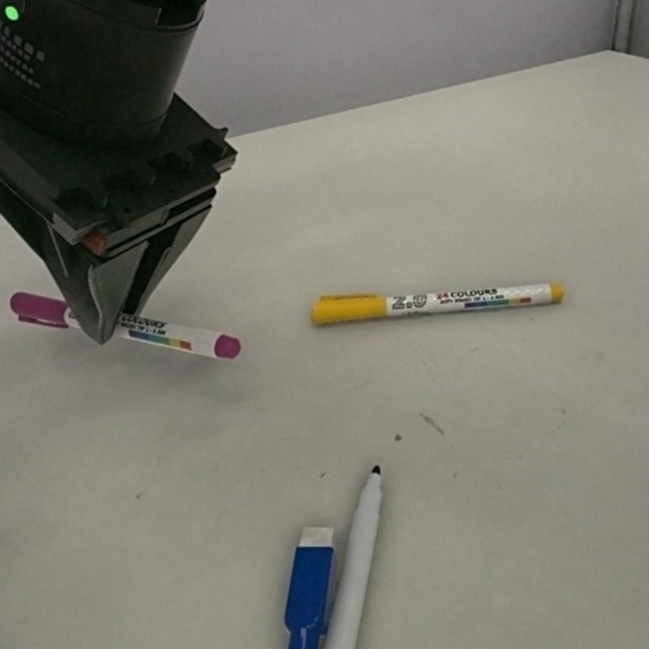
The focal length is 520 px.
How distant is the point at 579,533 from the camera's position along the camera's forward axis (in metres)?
0.183

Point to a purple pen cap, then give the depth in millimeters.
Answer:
(35,306), 275 millimeters

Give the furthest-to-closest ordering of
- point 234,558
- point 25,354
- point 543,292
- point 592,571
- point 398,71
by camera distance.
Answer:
point 398,71
point 25,354
point 543,292
point 234,558
point 592,571

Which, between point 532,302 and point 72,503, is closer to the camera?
point 72,503

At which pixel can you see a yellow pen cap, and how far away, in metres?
(330, 307), 0.292 metres

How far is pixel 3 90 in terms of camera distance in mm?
162

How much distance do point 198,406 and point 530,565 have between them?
0.539 ft

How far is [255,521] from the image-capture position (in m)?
0.214

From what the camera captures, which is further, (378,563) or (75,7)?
(378,563)

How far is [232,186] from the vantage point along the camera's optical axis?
48.0cm

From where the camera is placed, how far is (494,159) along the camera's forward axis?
43.4 cm

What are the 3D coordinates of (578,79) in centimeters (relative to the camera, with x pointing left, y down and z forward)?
(-30.2, -29.1, 57.0)

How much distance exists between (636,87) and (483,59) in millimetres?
207

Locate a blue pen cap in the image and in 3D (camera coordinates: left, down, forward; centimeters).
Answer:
(311,623), at (0.3, 9.0, 16.8)

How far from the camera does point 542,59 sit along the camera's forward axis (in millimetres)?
673

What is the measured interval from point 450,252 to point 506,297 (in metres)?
0.069

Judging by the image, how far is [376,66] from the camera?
623 millimetres

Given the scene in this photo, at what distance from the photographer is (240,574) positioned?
0.653 feet

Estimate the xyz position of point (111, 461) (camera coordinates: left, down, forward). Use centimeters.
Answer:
(9.4, 6.0, 25.2)

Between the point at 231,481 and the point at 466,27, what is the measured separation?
63.1 cm
